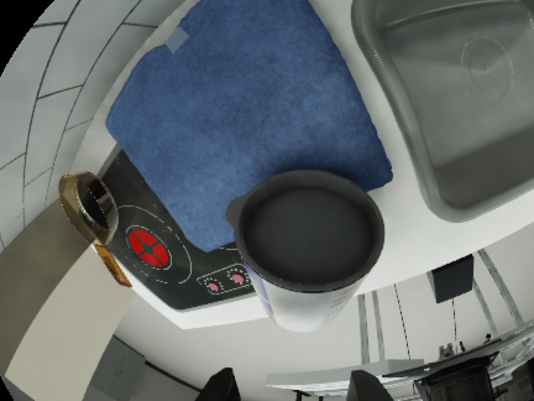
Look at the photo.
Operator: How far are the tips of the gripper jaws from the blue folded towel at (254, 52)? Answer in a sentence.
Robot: The blue folded towel is located 6 inches from the end effector's fingertips.
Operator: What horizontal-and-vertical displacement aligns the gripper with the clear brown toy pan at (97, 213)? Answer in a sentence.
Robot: To point right at the clear brown toy pan, I need to shift 8 inches left and 3 inches up.
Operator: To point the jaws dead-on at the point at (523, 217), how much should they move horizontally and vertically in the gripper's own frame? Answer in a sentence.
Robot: Lining up the fingers on the point at (523, 217) means moving them 8 inches right and 3 inches up.
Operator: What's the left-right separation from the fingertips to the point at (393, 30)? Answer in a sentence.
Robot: Relative to the jaws, the side-to-side position of the point at (393, 30) is 3 inches right.
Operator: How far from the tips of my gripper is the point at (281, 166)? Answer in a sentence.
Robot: Measured from the fingertips, the point at (281, 166) is 4 inches away.
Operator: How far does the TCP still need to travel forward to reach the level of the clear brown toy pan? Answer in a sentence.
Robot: The forward distance from the fingertips along the gripper's pointing direction to the clear brown toy pan is 4 inches.
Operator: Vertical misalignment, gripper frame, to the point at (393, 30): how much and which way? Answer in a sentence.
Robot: The gripper's vertical error to the point at (393, 30), expressed in its own frame, is 8 inches up.
